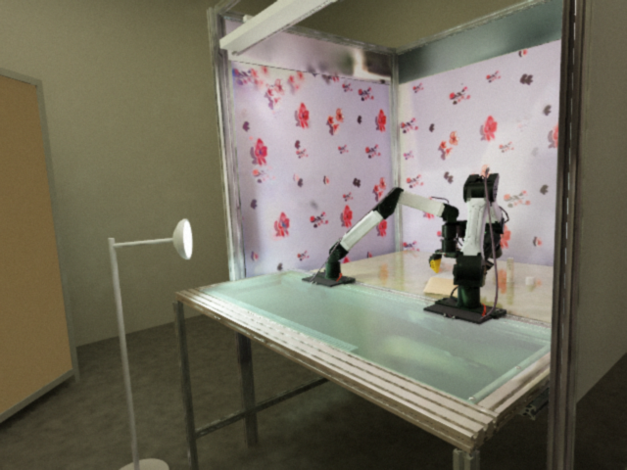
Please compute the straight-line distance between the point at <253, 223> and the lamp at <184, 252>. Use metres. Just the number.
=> 0.41
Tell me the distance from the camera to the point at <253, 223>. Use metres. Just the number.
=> 1.82
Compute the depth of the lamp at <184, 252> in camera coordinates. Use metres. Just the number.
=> 1.47
